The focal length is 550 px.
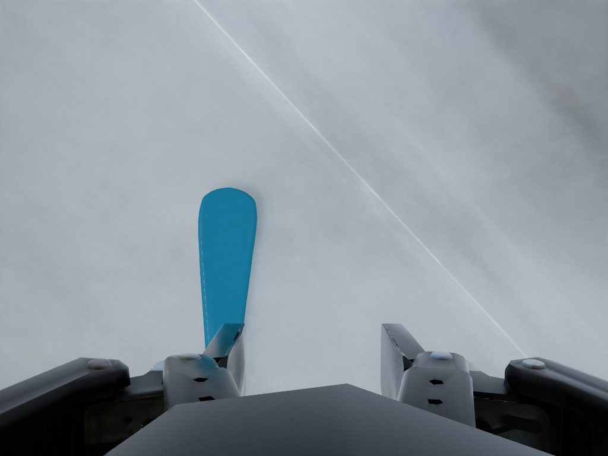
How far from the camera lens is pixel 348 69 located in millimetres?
199

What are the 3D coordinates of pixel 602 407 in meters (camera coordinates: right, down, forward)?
(0.052, 0.031, 0.095)

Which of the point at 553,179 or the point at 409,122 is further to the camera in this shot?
the point at 409,122

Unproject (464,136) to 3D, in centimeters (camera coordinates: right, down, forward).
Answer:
(5.1, -2.9, 17.5)

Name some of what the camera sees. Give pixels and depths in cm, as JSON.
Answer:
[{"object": "blue plastic knife", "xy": [223, 289], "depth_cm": 22.4}]

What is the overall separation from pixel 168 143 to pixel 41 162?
0.165ft

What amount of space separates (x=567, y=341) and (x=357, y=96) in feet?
0.43

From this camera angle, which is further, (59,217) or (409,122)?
(59,217)

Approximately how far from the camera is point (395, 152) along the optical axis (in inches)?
8.49

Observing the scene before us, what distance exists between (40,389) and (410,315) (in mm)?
165

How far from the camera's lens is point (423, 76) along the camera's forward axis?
0.549ft

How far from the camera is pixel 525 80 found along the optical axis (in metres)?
0.14

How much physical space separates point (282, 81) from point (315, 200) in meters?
0.05

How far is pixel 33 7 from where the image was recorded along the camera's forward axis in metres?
0.22

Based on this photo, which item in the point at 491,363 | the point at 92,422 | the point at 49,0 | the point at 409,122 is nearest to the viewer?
the point at 92,422

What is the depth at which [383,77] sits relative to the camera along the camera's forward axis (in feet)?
0.60

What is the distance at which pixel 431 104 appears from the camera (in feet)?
0.57

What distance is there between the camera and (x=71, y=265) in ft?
0.73
